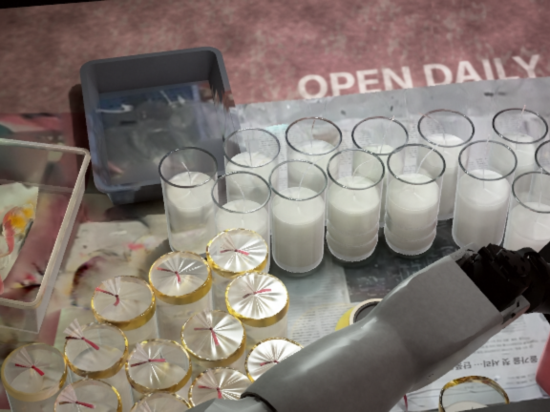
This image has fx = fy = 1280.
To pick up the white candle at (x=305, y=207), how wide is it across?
roughly 7 centimetres

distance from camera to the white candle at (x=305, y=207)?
I'd estimate 173 centimetres.

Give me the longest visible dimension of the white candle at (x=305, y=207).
Roughly 17 centimetres.

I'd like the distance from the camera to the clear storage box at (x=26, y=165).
It's 194 centimetres away.

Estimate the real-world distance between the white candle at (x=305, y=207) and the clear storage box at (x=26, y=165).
Roughly 47 centimetres.

